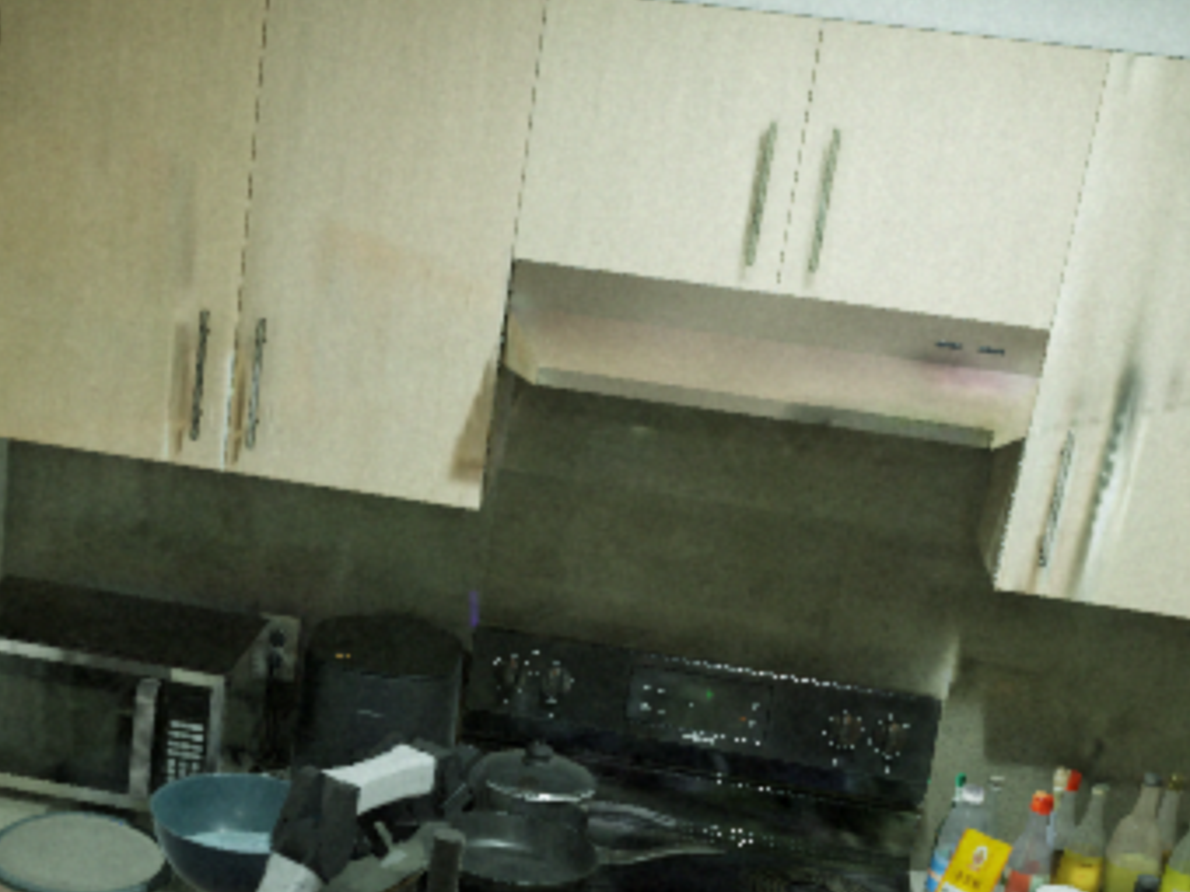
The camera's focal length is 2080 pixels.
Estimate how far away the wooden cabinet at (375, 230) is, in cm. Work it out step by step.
Actual size ≈ 40.2 cm
Opposite edges: (248, 215), (514, 248)
Size in pixels = √((514 - 248)² + (248 - 215)²) = 268 px
Depth = focal length · actual size / size in pixels = 2080 · 40.2 / 268 = 312.0 cm
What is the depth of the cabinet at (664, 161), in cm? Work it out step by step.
Actual size ≈ 38.1 cm
Opposite edges: (649, 276), (685, 4)
Size in pixels = √((685 - 649)² + (276 - 4)²) = 274 px
Depth = focal length · actual size / size in pixels = 2080 · 38.1 / 274 = 289.2 cm
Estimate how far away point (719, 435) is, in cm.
338.1
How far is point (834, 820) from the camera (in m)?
3.399
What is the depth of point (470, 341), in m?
3.115
